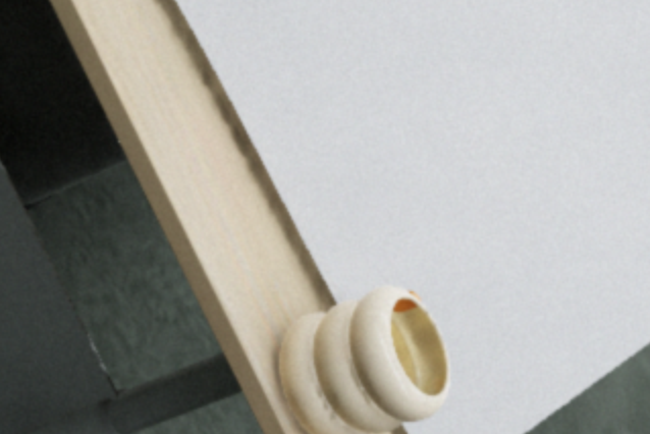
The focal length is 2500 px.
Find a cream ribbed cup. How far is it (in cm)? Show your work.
Location: (377, 341)
Edges: (339, 303), (389, 431)
Span in pixels = sqrt((389 - 339)^2 + (431 - 303)^2) = 137 px
Real span: about 10.2 cm
Depth = focal length * real span / span in pixels = 2500 * 10.2 / 137 = 186.1 cm
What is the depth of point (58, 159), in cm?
245.8
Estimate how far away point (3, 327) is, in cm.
208.1
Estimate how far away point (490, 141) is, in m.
2.022
